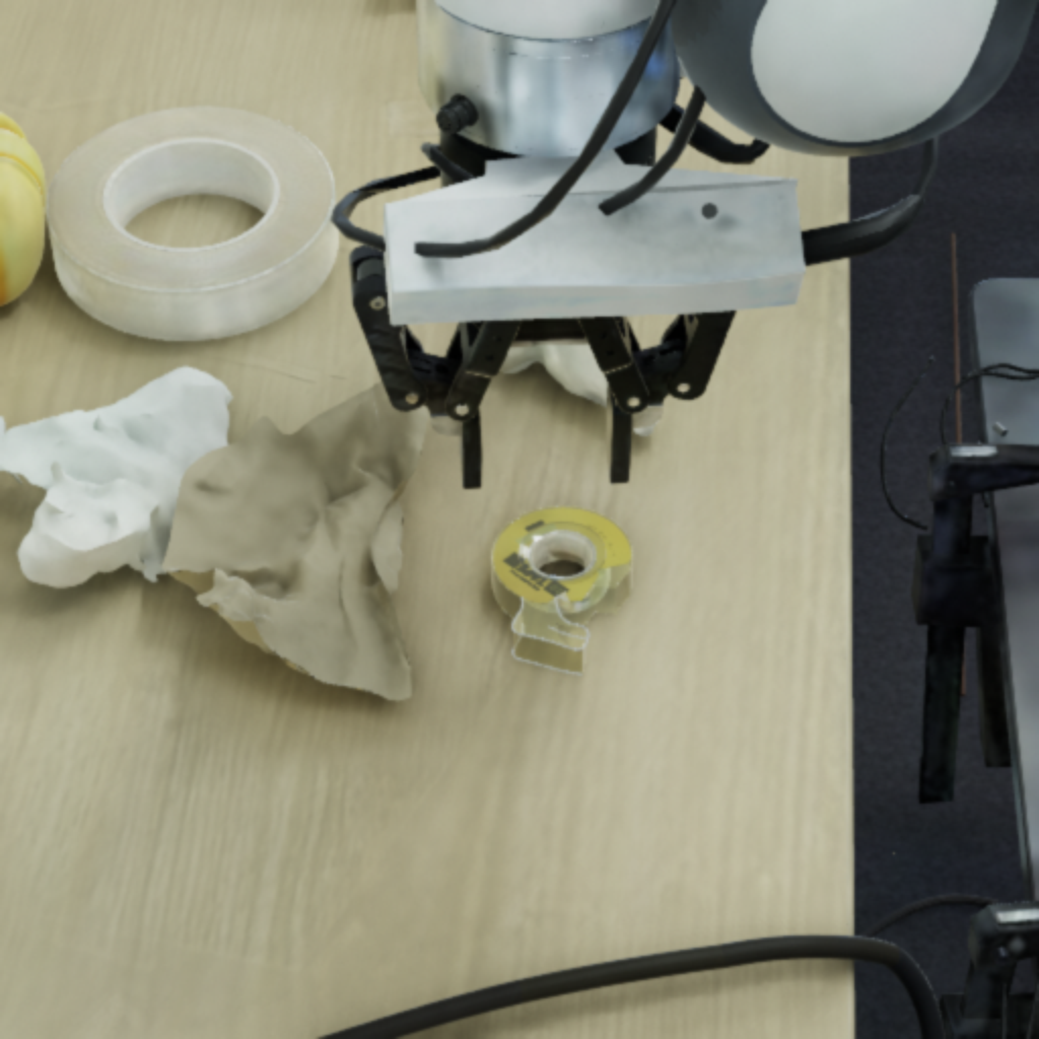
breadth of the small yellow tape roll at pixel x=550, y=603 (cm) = 5.4
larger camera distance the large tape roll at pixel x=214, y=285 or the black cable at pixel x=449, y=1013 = large tape roll
